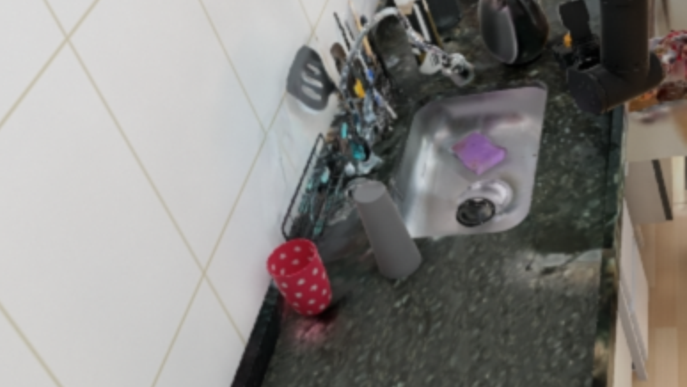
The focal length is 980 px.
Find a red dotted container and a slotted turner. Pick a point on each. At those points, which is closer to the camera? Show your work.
Red dotted container: pixel (306, 281), depth: about 165.2 cm
Slotted turner: pixel (299, 70), depth: about 191.7 cm
Compare the depths: 165.2 < 191.7
Closer: red dotted container
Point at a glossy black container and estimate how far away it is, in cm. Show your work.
Position in the image: (517, 45)
Edges: (479, 18), (548, 18)
Size in the image = 548 - 479 = 69 px
True size: about 13.6 cm
Distance from the camera = focal length * true size / size in the image = 980 * 13.6 / 69 = 193.2 cm
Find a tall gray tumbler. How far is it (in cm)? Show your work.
Position in the image: (400, 244)
Edges: (361, 184), (406, 275)
Size in the image = sqrt((406 - 361)^2 + (275 - 184)^2) = 102 px
True size: about 18.0 cm
Distance from the camera = focal length * true size / size in the image = 980 * 18.0 / 102 = 172.9 cm
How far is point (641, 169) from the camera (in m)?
2.551
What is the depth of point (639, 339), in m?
2.361
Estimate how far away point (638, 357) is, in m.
2.371
